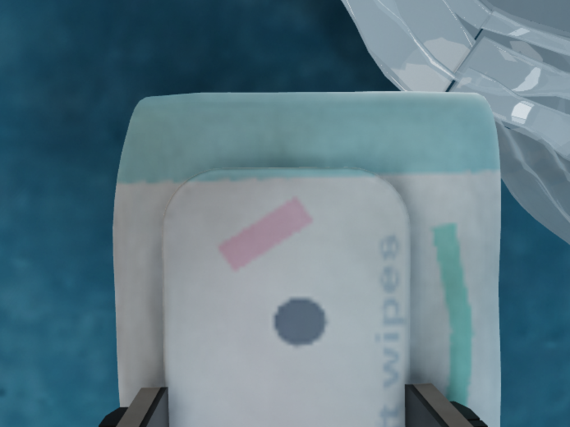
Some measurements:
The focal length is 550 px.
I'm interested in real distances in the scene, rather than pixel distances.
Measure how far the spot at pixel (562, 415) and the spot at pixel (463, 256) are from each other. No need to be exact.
Straight-line distance, the spot at pixel (562, 415) to the spot at pixel (463, 256): 14 centimeters.
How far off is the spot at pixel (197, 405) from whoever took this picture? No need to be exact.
From where the picture was taken, the spot at pixel (197, 405) is about 14 centimeters away.
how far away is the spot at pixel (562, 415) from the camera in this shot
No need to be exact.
The camera is separated from the spot at pixel (562, 415) by 24 centimeters.
